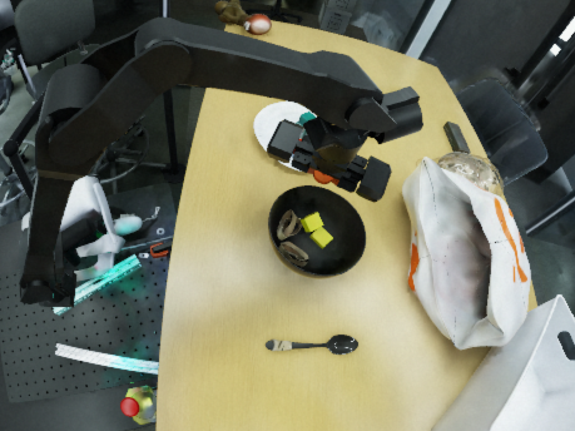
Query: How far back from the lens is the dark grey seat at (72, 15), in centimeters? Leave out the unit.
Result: 98.9
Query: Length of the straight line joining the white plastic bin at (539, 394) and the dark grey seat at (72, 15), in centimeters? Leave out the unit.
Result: 223.4
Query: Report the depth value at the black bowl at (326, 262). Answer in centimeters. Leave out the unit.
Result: 54.0
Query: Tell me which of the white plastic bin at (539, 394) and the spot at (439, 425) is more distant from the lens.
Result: white plastic bin at (539, 394)
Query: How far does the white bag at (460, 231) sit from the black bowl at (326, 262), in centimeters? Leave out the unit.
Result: 35.0
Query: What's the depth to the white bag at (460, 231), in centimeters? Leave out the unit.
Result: 63.4
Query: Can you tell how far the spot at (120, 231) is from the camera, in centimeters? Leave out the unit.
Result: 56.3
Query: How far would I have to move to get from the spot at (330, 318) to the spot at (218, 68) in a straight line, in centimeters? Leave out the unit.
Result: 42.7
